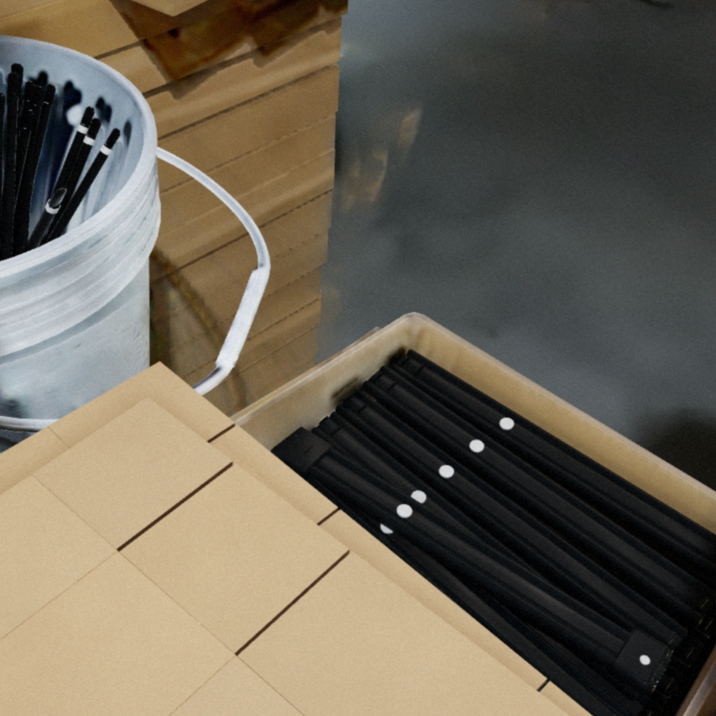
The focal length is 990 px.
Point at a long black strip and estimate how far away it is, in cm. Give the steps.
Pixel: (616, 650)
Opposite edges: (287, 437), (662, 675)
Size in pixels = √((662 − 287)² + (675 − 437)²) = 444 px
Actual size ≈ 28.4 cm
Distance = focal length × actual size / size in pixels = 990 × 28.4 / 444 = 63.3 cm
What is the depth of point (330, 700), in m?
0.310
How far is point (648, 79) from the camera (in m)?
2.349
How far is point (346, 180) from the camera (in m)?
1.979
